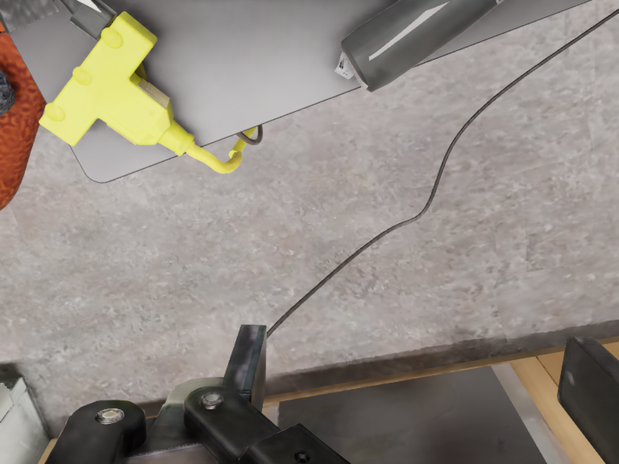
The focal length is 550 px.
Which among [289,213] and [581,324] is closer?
[289,213]

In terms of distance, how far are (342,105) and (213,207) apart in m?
0.380

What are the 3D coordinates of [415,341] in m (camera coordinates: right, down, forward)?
(0.279, 0.287, 1.452)

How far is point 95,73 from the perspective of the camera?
0.417m

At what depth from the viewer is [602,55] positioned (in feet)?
3.947

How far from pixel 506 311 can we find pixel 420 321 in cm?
22.4

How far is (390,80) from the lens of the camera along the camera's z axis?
0.434m

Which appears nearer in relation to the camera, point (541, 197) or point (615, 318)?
point (541, 197)

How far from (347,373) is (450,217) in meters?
0.501

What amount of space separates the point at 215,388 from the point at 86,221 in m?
1.284

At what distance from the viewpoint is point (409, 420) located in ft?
3.874

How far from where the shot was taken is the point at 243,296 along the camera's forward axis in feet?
4.546

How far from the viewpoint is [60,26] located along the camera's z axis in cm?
44.0

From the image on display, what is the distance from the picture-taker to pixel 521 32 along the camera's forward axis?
1.179 m

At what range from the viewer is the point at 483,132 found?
1.256 m

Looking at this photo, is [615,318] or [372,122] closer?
[372,122]

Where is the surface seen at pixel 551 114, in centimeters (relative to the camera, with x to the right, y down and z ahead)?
(54.7, -26.5, 124.7)
